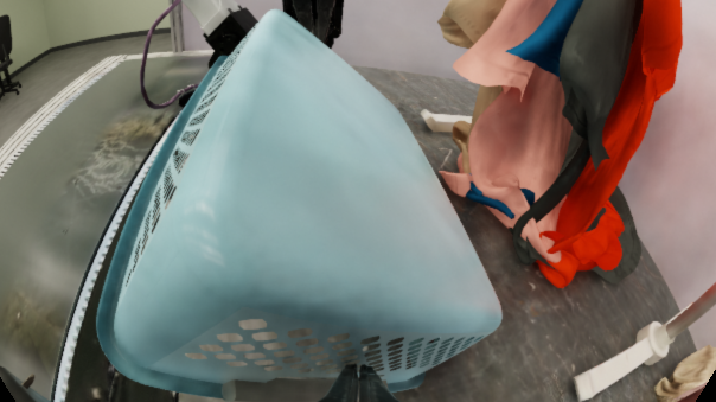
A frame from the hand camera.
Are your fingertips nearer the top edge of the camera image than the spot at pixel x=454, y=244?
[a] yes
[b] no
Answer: [b]
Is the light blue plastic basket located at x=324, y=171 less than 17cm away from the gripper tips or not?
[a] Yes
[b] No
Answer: [a]
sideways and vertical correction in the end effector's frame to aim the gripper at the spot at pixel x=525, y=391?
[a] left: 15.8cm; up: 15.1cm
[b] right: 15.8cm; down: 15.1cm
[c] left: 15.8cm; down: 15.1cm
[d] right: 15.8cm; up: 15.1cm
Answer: [b]
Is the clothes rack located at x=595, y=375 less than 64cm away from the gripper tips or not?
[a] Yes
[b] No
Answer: [a]
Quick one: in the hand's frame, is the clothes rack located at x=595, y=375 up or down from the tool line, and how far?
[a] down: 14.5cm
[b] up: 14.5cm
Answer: [a]
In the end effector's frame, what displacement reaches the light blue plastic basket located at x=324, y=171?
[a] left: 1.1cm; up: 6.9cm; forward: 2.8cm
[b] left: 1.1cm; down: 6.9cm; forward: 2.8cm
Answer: [a]
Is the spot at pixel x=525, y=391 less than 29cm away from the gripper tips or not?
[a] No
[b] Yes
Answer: [b]
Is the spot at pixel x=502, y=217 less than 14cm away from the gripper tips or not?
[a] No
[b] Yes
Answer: [a]
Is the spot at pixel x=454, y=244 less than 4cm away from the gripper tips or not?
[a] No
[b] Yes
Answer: [a]
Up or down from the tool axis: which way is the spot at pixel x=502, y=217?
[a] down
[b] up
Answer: [a]
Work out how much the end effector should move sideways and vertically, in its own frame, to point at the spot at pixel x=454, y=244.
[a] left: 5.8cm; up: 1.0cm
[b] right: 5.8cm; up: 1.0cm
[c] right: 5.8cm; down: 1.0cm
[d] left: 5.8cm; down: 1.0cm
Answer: [b]
